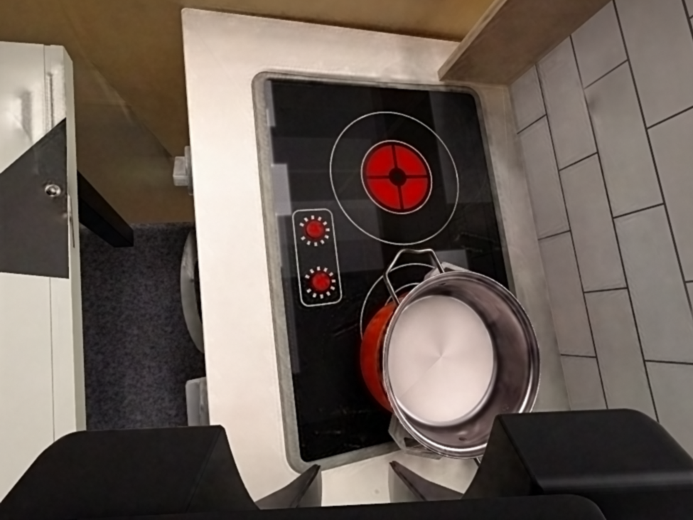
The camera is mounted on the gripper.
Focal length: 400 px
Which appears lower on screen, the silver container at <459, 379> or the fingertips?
The fingertips.
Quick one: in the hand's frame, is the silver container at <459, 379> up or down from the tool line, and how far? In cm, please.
Down 3.5 centimeters.
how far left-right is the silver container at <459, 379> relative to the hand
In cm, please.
Right 6.5 centimeters.
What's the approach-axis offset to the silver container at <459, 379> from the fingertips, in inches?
~3.5 inches.
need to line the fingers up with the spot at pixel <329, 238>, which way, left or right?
Left.
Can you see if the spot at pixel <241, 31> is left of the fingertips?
Yes.
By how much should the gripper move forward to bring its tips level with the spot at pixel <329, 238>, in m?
~0.156 meters.
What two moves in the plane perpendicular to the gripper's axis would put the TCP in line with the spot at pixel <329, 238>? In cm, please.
Left 1.3 centimeters, up 3.2 centimeters.
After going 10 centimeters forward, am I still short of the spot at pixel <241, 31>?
Yes.
